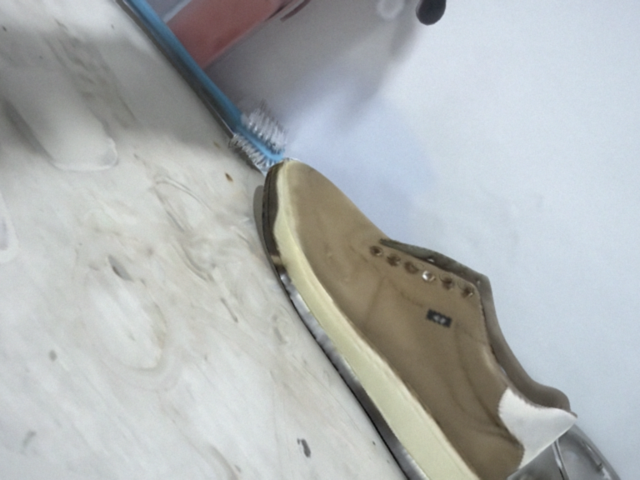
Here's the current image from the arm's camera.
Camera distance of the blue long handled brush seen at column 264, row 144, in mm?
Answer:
552mm
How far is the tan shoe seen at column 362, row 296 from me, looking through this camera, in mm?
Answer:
445mm
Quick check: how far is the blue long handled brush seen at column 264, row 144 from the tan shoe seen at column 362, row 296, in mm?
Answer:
178mm
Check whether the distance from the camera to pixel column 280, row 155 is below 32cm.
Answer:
Nope
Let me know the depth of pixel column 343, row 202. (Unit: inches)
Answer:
19.2in
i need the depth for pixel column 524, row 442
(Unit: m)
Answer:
0.430m
